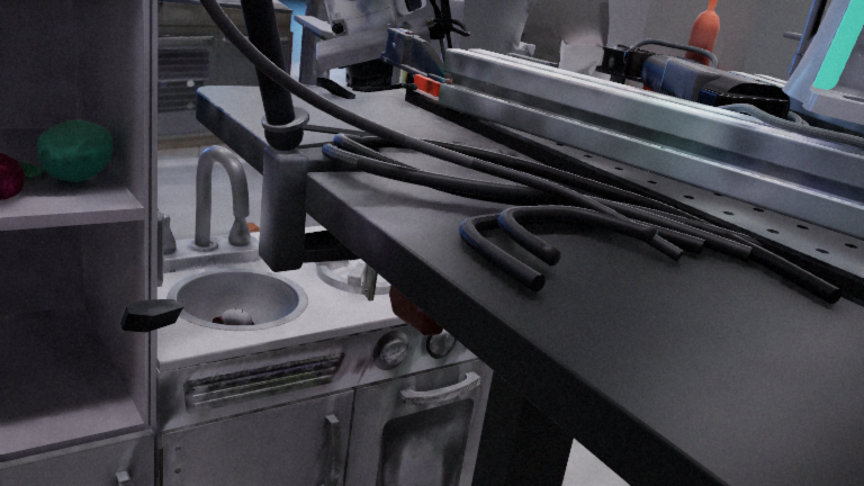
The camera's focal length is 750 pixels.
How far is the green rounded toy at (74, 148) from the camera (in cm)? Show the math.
Real size ~ 6.1 cm
Opposite edges: (74, 119), (74, 181)
Size in pixels = 181 - 119 = 62 px
Depth = focal length * real size / size in pixels = 750 * 6.1 / 62 = 73.8 cm
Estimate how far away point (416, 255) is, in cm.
30.6
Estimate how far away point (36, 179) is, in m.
0.729
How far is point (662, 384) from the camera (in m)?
0.235
